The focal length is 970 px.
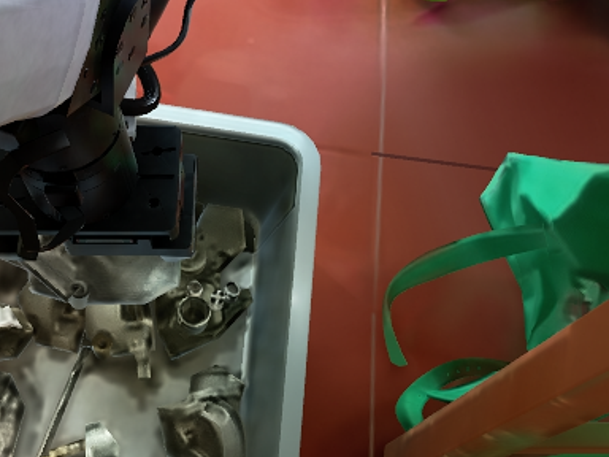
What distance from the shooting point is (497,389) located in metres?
0.59

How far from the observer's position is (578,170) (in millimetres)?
766

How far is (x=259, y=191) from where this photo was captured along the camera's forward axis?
0.85 meters

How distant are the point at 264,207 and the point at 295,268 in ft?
0.44

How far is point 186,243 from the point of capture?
52.2cm

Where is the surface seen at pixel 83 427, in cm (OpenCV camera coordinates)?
(-18.3, 16.5, 80.5)

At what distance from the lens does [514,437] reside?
59.6cm

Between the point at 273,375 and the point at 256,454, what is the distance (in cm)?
6.4

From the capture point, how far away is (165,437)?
30.77 inches

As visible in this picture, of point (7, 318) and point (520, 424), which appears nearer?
point (520, 424)

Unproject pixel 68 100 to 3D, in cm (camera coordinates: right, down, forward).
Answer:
(-8.5, -4.6, 35.4)

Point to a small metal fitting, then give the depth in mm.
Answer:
(99, 451), 771 mm

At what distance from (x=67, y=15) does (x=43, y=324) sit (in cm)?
50.7

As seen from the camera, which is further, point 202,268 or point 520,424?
point 202,268

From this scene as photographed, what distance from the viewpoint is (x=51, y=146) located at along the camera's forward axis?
1.359ft

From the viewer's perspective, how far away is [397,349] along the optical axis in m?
0.87

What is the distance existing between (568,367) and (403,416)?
316 millimetres

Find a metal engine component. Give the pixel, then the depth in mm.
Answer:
(210, 440), 773 mm

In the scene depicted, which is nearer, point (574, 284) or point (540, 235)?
point (540, 235)
